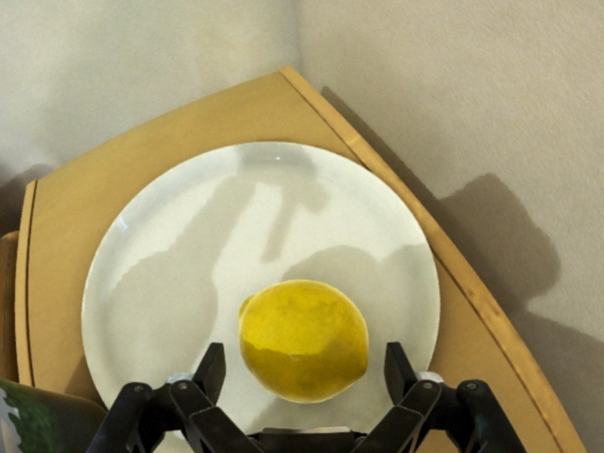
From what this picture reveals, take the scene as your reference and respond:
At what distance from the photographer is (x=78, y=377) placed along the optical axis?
0.190m

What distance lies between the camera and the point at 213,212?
0.842ft

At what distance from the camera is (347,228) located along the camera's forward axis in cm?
24.0

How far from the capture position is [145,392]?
10.4 centimetres

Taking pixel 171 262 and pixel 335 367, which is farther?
pixel 171 262

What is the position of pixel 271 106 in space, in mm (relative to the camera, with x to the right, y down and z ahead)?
(-34, -135, 338)

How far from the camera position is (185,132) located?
0.326 metres

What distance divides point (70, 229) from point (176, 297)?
16.2 centimetres

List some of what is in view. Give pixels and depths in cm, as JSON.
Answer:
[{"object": "yellow lemon", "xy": [306, 339], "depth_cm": 13.5}]

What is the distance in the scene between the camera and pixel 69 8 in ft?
0.982

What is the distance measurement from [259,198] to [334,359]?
0.160 metres

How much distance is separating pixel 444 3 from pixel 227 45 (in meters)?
0.394

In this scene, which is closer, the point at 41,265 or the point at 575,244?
the point at 575,244

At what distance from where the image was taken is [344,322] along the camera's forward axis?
5.66 inches

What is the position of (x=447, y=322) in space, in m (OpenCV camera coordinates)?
(0.103, 0.069, 0.201)

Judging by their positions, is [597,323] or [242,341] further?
[597,323]

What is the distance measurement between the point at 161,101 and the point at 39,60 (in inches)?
9.56

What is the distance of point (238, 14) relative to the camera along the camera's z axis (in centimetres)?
45.0
